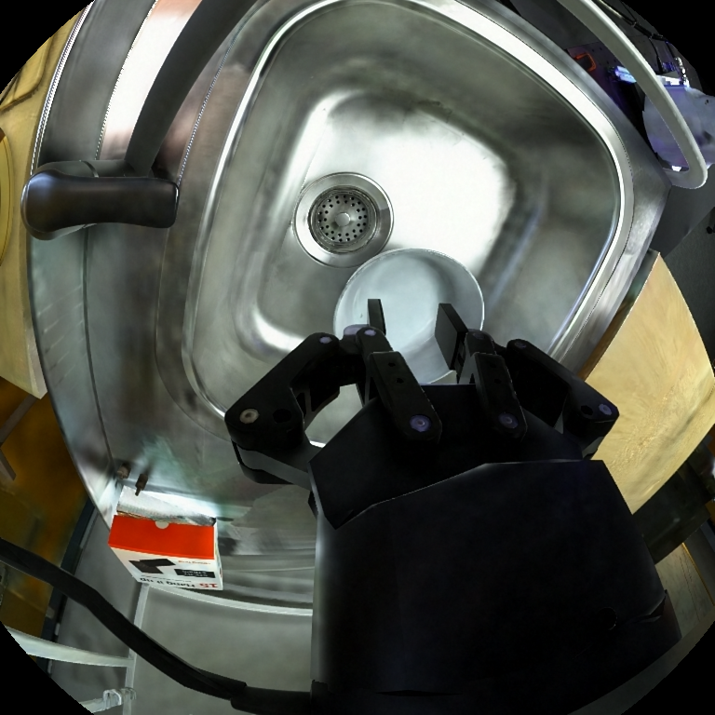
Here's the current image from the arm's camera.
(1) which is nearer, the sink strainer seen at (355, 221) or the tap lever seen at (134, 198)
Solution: tap lever
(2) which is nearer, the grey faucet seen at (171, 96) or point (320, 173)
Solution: grey faucet seen at (171, 96)
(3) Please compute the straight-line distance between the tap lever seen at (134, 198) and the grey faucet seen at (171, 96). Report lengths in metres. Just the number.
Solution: 0.080
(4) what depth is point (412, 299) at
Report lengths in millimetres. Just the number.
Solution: 390
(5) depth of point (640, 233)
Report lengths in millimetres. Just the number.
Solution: 213
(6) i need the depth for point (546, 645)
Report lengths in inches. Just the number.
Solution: 0.7
